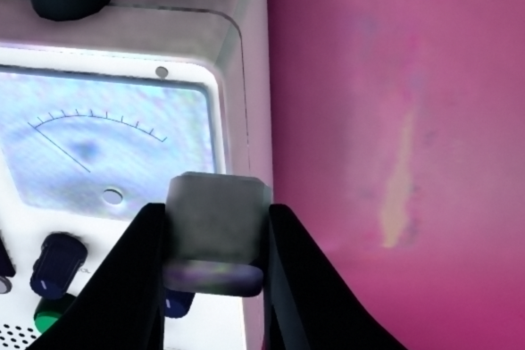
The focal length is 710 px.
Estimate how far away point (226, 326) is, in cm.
24.9
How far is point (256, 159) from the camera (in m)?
0.238
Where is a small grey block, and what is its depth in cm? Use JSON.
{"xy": [229, 235], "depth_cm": 10.0}
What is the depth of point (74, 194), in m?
0.211
